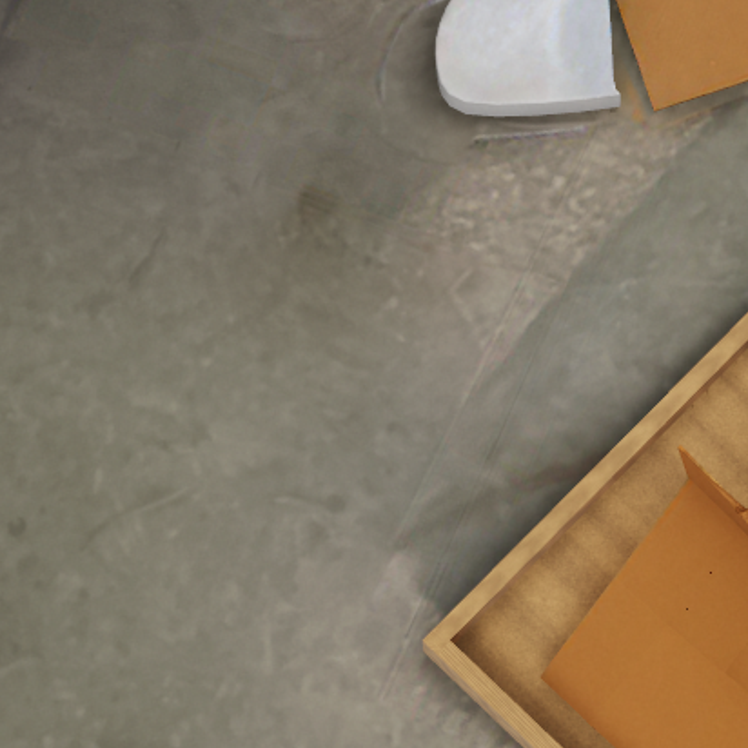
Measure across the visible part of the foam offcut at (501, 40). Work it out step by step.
Actual size ~ 7.3 cm
Edges: (435, 47), (609, 31)
Size in pixels = sqrt((609 - 435)**2 + (47 - 31)**2) = 175 px
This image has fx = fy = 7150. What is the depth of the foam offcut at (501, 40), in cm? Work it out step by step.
Depth = focal length * actual size / size in pixels = 7150 * 7.3 / 175 = 298.3 cm
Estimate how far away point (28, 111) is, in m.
3.003
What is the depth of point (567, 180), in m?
3.000
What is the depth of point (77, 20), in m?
3.011
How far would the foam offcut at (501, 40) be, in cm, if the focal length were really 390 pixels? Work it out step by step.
Depth = focal length * actual size / size in pixels = 390 * 7.3 / 175 = 16.3 cm
